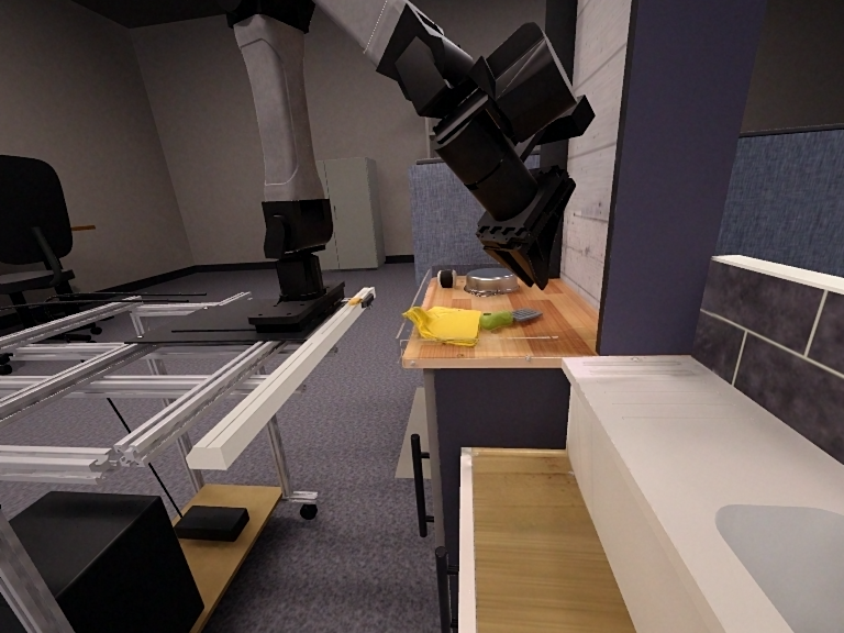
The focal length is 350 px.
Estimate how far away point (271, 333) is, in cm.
46.0
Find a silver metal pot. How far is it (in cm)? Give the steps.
Location: (478, 277)
Opposite edges: (465, 282), (517, 282)
Size in the image = 517 - 465 = 52 px
Actual size ≈ 8.7 cm
Depth = focal length * actual size / size in the image = 350 * 8.7 / 52 = 58.6 cm
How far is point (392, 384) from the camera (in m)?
1.517
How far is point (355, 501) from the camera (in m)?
0.934
